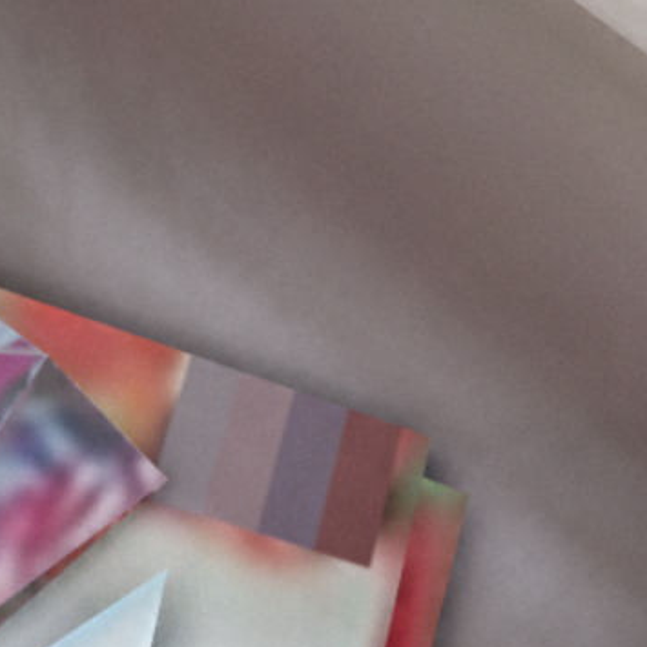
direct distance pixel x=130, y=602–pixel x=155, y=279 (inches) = 3
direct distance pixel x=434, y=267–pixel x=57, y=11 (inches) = 4
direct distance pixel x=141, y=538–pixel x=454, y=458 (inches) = 2
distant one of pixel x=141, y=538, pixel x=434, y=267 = pixel x=434, y=267
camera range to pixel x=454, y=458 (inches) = 9
